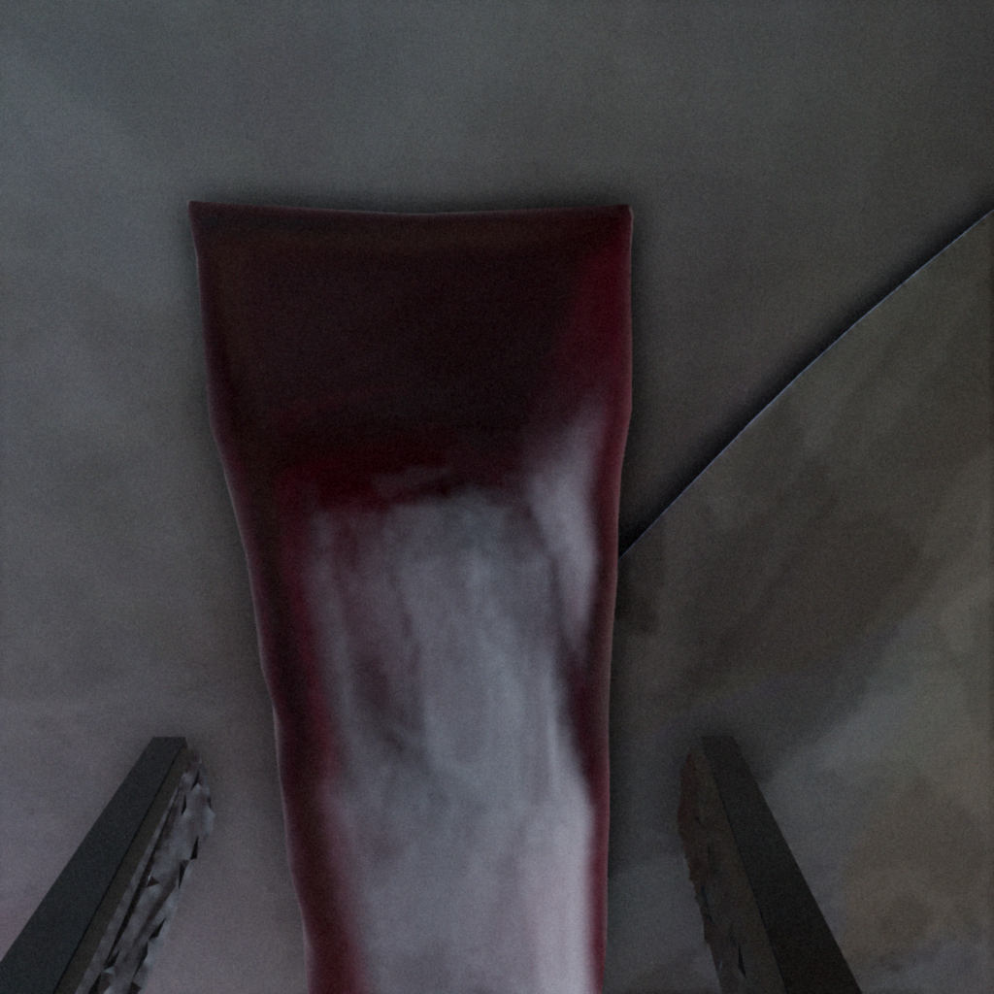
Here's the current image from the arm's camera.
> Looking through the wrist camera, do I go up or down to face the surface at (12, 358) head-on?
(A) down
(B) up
(B) up
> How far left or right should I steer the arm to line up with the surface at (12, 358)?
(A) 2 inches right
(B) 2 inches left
(B) 2 inches left
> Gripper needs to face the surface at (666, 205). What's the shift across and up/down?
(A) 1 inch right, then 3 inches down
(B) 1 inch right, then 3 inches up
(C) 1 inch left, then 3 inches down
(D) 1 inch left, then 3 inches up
(B) 1 inch right, then 3 inches up
